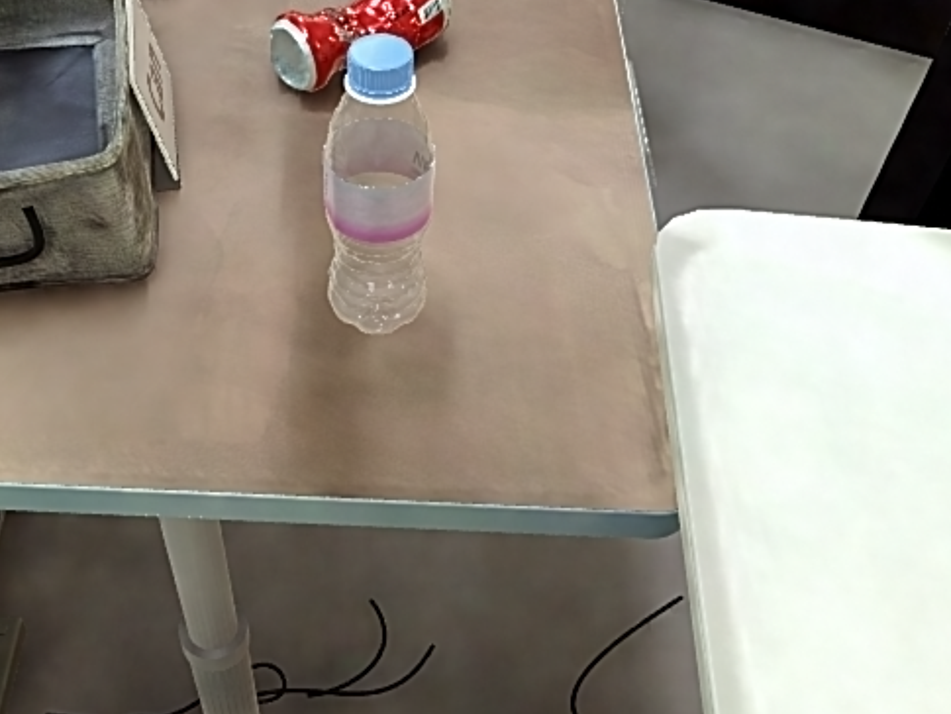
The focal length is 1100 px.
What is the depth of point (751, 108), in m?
2.143
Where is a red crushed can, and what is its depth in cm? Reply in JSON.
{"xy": [402, 10], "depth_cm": 76.2}
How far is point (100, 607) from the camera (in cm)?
147.5
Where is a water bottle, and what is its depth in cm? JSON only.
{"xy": [397, 193], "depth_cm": 53.8}
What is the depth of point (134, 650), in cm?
143.7
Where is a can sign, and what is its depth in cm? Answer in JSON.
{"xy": [157, 73], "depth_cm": 72.7}
